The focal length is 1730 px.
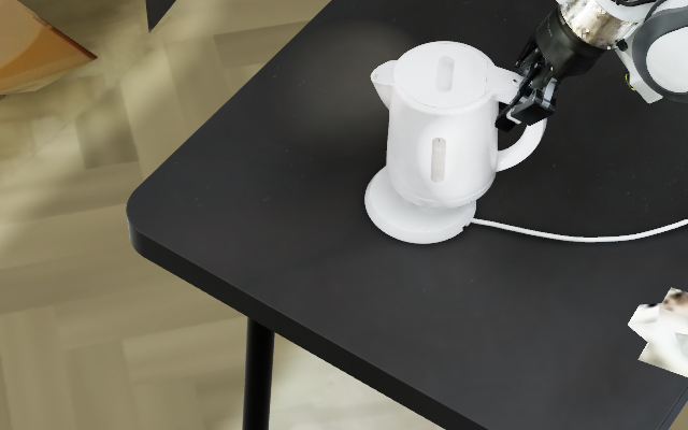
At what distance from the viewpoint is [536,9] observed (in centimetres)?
236.8

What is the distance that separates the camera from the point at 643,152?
7.203 feet

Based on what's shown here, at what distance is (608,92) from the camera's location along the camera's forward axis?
2.26 m

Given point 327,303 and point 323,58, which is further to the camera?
point 323,58

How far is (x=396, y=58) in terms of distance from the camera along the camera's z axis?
2.30 m

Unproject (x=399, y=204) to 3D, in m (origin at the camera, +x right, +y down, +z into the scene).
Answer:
(0.067, -0.012, 2.109)

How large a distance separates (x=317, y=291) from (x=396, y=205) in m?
0.15

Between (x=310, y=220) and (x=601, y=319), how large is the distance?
0.37 m

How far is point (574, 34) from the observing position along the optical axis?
187.4 centimetres

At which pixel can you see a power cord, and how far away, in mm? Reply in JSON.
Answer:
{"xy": [643, 234], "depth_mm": 2097}

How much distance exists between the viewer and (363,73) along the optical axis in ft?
7.48

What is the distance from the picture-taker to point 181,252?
6.812 ft

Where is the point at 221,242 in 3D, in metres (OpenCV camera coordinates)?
(-0.147, 0.033, 2.087)

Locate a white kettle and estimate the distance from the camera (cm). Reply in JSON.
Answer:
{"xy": [436, 104], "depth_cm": 194.9}

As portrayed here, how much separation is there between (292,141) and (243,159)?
0.228 feet

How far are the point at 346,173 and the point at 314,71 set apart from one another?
0.19 metres

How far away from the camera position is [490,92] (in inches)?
77.28

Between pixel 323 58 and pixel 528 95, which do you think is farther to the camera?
pixel 323 58

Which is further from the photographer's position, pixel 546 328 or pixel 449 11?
pixel 449 11
